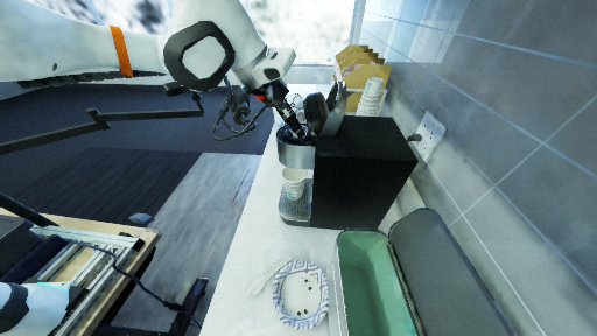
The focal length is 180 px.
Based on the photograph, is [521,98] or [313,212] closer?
[521,98]

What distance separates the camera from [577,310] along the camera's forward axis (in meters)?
0.24

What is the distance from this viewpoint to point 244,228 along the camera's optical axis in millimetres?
626

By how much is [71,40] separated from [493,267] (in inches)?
32.43

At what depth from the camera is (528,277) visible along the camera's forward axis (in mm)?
297

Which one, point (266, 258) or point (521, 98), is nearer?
point (521, 98)

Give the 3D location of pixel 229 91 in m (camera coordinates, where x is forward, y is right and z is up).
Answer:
(0.392, -0.153, 0.168)

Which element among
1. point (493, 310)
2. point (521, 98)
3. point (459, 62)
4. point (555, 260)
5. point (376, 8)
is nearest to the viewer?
point (493, 310)

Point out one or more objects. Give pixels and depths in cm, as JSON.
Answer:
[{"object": "paper cup", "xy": [293, 177], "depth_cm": 67.3}]

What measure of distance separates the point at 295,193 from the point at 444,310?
1.468ft

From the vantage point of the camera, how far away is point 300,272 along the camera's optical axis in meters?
0.52

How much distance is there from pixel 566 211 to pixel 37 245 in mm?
1332

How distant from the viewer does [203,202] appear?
176.1 cm

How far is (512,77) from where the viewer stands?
0.34 m

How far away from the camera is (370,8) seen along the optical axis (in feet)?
4.13

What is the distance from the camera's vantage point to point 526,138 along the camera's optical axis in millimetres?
310

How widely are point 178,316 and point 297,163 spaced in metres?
1.17

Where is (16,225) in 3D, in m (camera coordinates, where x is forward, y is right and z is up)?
(0.547, -0.865, -0.177)
